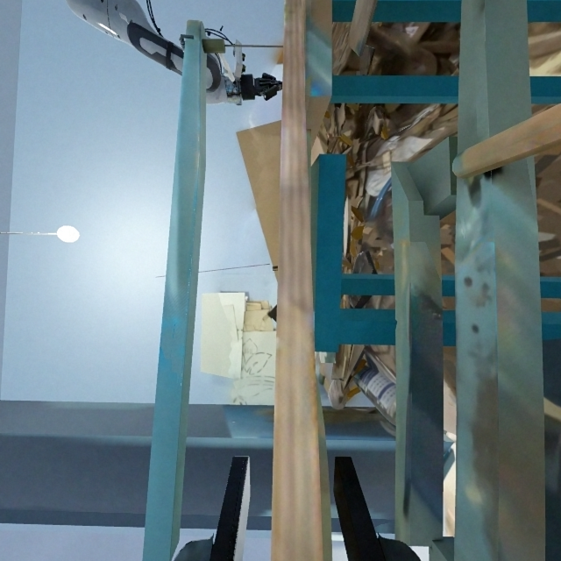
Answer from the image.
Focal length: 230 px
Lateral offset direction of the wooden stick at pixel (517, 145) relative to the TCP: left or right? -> right
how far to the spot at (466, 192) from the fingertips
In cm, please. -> about 29.2 cm
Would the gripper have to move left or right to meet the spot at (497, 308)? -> right
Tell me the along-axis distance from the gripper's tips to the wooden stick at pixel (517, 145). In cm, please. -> about 9.5 cm
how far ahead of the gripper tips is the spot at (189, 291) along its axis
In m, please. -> about 0.330 m
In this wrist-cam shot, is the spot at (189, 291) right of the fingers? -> no
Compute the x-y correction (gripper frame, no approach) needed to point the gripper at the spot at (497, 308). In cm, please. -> 19.0 cm right / 4.0 cm up
